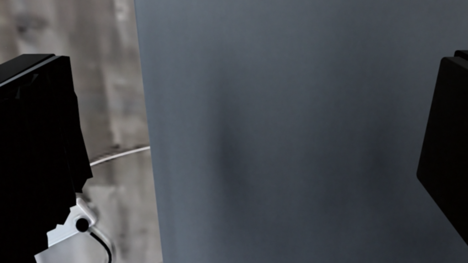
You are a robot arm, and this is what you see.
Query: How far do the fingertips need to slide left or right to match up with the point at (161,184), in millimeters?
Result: Left: 50 millimeters.
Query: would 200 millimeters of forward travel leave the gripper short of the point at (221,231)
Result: No.
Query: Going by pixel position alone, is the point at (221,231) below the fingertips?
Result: Yes.
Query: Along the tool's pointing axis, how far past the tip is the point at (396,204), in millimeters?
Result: 121 millimeters.
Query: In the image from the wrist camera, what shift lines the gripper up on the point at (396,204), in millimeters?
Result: Right: 91 millimeters, then down: 107 millimeters.
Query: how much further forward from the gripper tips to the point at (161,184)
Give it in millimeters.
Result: 122 millimeters.
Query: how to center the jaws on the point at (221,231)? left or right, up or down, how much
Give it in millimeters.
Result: Left: 14 millimeters, then down: 130 millimeters.
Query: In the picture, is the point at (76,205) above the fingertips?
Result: No.
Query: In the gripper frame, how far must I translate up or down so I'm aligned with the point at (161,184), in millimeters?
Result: Down: 96 millimeters.
